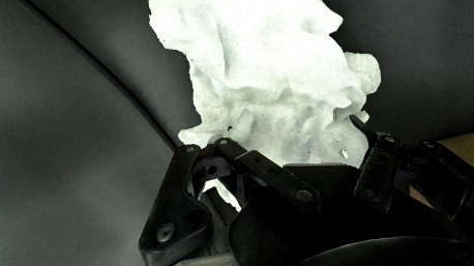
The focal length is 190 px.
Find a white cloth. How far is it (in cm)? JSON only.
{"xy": [277, 49], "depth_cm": 13.3}
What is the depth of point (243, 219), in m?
0.071
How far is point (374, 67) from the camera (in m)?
0.147
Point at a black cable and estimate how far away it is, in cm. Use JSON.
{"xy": [164, 136], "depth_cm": 19.1}
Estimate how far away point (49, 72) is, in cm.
17.2
